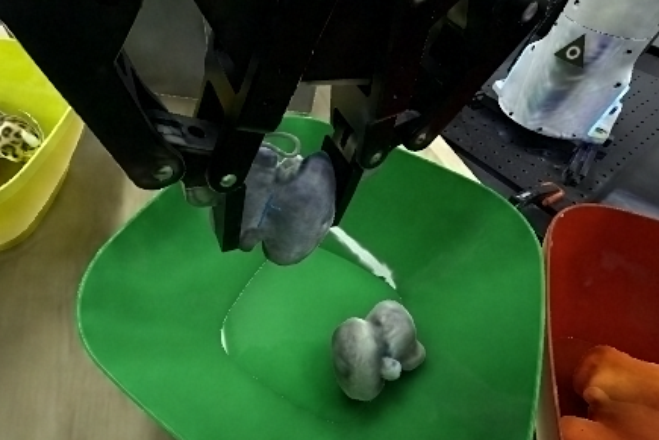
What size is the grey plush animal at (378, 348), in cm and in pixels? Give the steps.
Actual size ≈ 5.2 cm
Edges: (334, 373), (415, 329)
Size in the image = √((415 - 334)² + (373 - 329)²) = 92 px
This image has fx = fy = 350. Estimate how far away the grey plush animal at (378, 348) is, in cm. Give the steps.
Distance = focal length · actual size / size in the image = 350 · 5.2 / 92 = 19.8 cm
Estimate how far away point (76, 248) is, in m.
0.259
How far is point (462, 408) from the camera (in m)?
0.164
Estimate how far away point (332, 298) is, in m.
0.245
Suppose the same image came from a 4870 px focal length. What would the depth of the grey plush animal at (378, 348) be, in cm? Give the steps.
Distance = focal length · actual size / size in the image = 4870 · 5.2 / 92 = 275.3 cm
